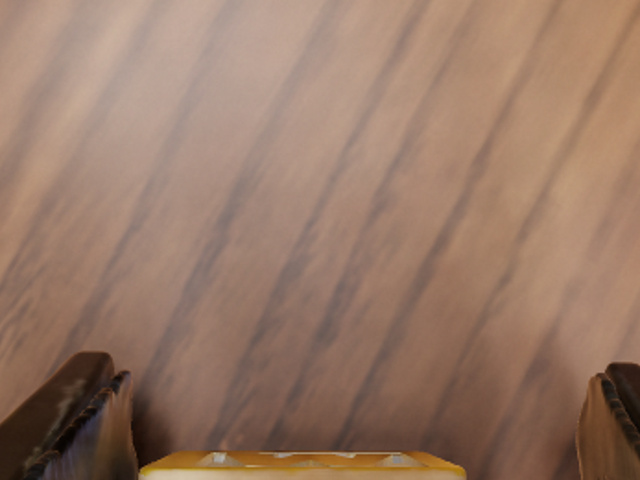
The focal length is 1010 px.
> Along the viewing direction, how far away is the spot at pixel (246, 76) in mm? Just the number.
126
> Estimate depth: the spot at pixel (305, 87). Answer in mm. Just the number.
126
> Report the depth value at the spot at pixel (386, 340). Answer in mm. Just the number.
121
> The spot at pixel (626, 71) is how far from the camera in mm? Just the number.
127
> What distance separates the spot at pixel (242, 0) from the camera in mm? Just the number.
127
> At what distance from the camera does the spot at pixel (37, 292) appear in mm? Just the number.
121
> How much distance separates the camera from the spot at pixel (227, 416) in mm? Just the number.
119
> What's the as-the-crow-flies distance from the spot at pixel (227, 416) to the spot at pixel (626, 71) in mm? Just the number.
66
